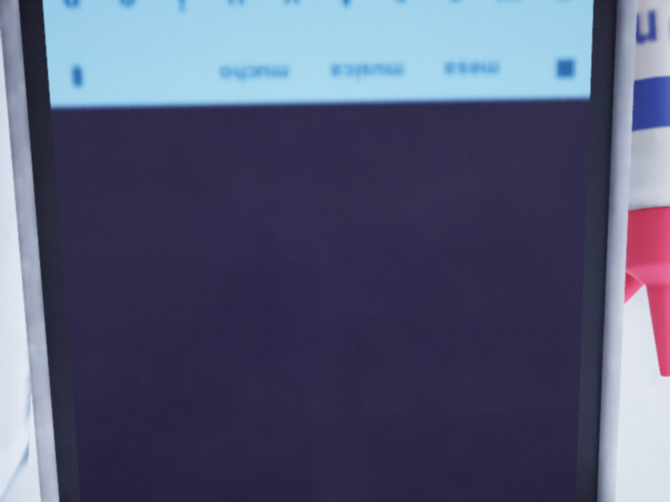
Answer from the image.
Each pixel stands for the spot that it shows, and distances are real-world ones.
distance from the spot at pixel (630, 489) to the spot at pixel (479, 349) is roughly 21 centimetres
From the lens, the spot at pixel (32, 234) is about 9 centimetres away.
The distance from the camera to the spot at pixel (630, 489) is 27 centimetres.
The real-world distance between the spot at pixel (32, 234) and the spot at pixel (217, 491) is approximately 4 centimetres.
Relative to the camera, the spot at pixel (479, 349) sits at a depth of 9 centimetres.
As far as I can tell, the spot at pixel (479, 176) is 9 centimetres from the camera.
